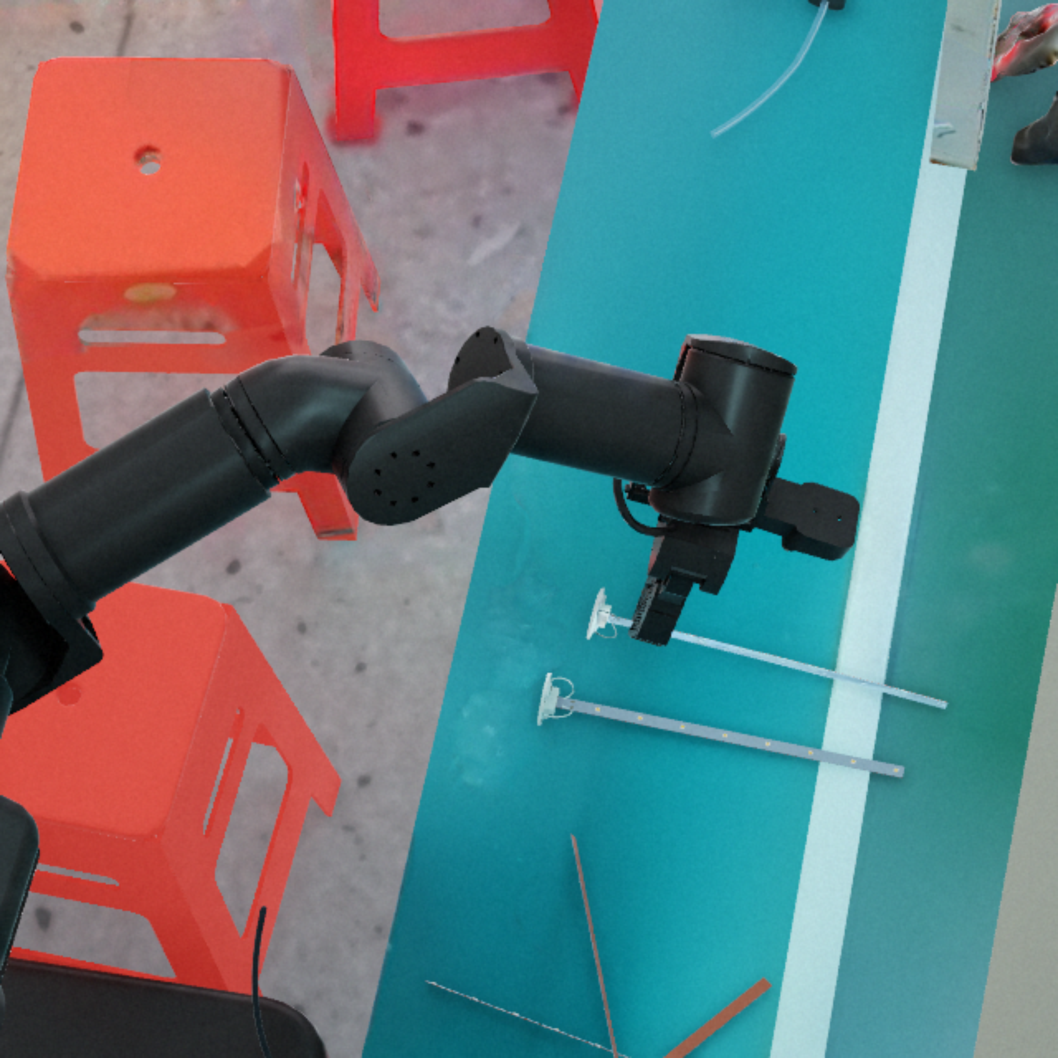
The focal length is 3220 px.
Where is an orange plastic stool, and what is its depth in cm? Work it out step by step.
Pixel: (225, 217)
Edges: (78, 56), (209, 373)
Size in pixels = sqrt((209 - 78)**2 + (373 - 56)**2) = 343 px
Physical size ~ 34.2 cm
Depth = focal length * physical size / size in pixels = 3220 * 34.2 / 343 = 321.1 cm
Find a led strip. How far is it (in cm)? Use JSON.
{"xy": [906, 695], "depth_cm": 253.6}
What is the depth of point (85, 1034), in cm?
288.1
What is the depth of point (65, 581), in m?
2.076
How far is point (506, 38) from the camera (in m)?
3.592
